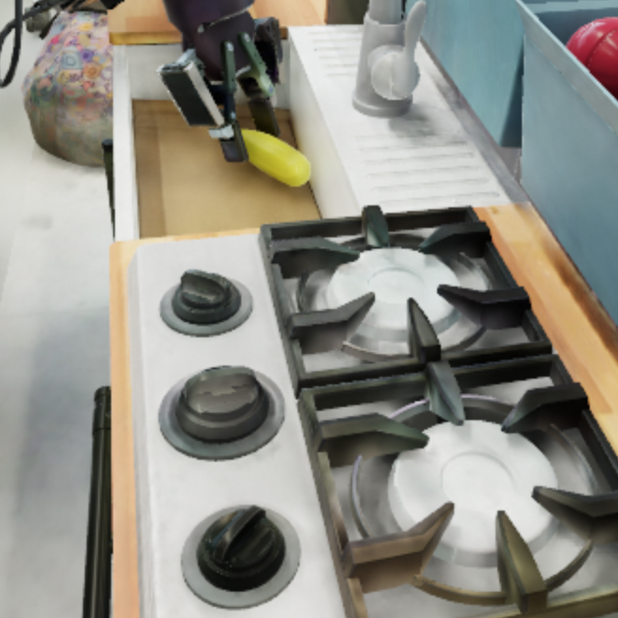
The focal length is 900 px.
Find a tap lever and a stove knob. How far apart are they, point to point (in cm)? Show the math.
Tap lever: at (385, 74), depth ≈ 67.0 cm
Stove knob: at (247, 551), depth ≈ 35.5 cm
Difference in the image plane ≈ 24.5 cm
Depth difference = 67.0 − 35.5 = 31.5 cm
Distance = √(difference in the image plane² + depth difference²) = √(24.5² + 31.5²) = 39.9 cm
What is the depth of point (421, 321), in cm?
46.7
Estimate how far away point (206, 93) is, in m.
0.735
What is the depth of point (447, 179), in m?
0.650
